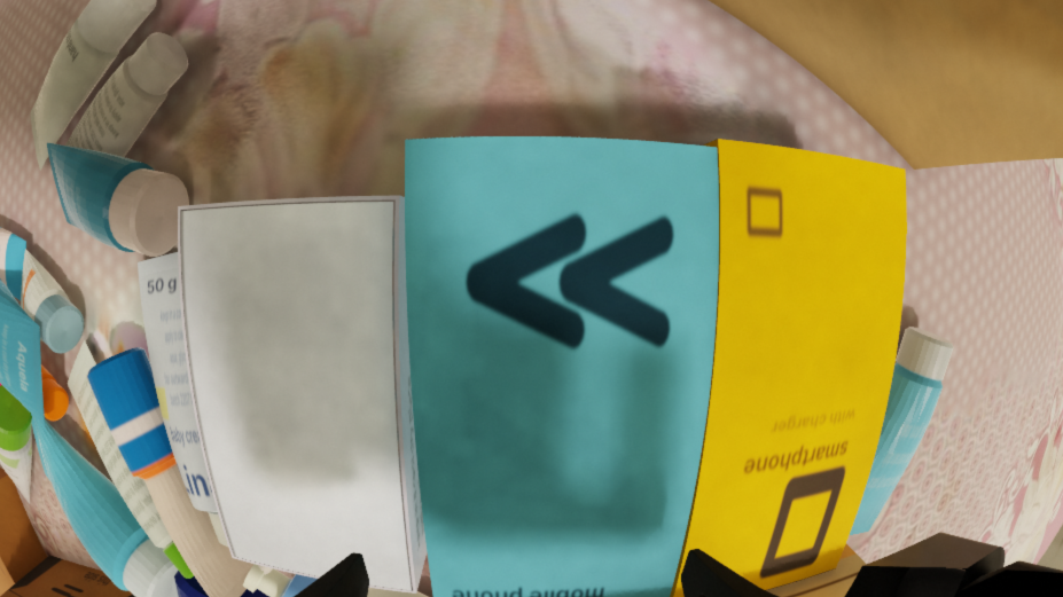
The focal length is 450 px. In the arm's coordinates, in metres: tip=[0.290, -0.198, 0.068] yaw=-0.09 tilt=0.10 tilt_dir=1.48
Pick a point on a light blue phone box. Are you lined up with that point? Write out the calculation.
Light blue phone box: pixel (589, 473)
Where the gripper would land: (525, 538)
Error right in the picture ≈ 0.020 m
Error up in the picture ≈ 0.025 m
Picture right, in the arm's axes = (cos(yaw), sin(yaw)) = (cos(-0.09), sin(-0.09)) = (0.996, -0.090)
Picture up, in the arm's axes = (-sin(yaw), cos(yaw)) = (0.090, 0.996)
Move = error right × picture right + error up × picture up = 0.020 × (0.996, -0.090) + 0.025 × (0.090, 0.996) = (0.022, 0.023) m
Target = tip + move = (0.290, -0.198) + (0.022, 0.023) = (0.312, -0.175) m
Distance to move = √(0.022² + 0.023²) = 0.032 m
Lined up (within 0.02 m)? 0.032 ≥ 0.02, so no
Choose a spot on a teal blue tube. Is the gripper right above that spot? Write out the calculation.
Teal blue tube: pixel (115, 207)
Where the gripper would land: (525, 538)
Error right in the picture ≈ -0.174 m
Error up in the picture ≈ 0.117 m
Picture right, in the arm's axes = (cos(yaw), sin(yaw)) = (cos(-0.09), sin(-0.09)) = (0.996, -0.090)
Picture up, in the arm's axes = (-sin(yaw), cos(yaw)) = (0.090, 0.996)
Move = error right × picture right + error up × picture up = -0.174 × (0.996, -0.090) + 0.117 × (0.090, 0.996) = (-0.163, 0.132) m
Target = tip + move = (0.290, -0.198) + (-0.163, 0.132) = (0.127, -0.066) m
Distance to move = √((-0.163)² + 0.132²) = 0.210 m
Lined up (within 0.02 m)? 0.210 ≥ 0.02, so no
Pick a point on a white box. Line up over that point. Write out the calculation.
White box: pixel (306, 308)
Where the gripper would land: (525, 538)
Error right in the picture ≈ -0.074 m
Error up in the picture ≈ 0.074 m
Picture right, in the arm's axes = (cos(yaw), sin(yaw)) = (cos(-0.09), sin(-0.09)) = (0.996, -0.090)
Picture up, in the arm's axes = (-sin(yaw), cos(yaw)) = (0.090, 0.996)
Move = error right × picture right + error up × picture up = -0.074 × (0.996, -0.090) + 0.074 × (0.090, 0.996) = (-0.067, 0.080) m
Target = tip + move = (0.290, -0.198) + (-0.067, 0.080) = (0.223, -0.118) m
Distance to move = √((-0.067)² + 0.080²) = 0.104 m
Already lined up (within 0.02 m)? 0.104 ≥ 0.02, so no
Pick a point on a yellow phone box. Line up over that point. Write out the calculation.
Yellow phone box: pixel (774, 485)
Where the gripper would land: (525, 538)
Error right in the picture ≈ 0.089 m
Error up in the picture ≈ 0.013 m
Picture right, in the arm's axes = (cos(yaw), sin(yaw)) = (cos(-0.09), sin(-0.09)) = (0.996, -0.090)
Picture up, in the arm's axes = (-sin(yaw), cos(yaw)) = (0.090, 0.996)
Move = error right × picture right + error up × picture up = 0.089 × (0.996, -0.090) + 0.013 × (0.090, 0.996) = (0.090, 0.005) m
Target = tip + move = (0.290, -0.198) + (0.090, 0.005) = (0.380, -0.193) m
Distance to move = √(0.090² + 0.005²) = 0.090 m
Already lined up (within 0.02 m)? 0.090 ≥ 0.02, so no
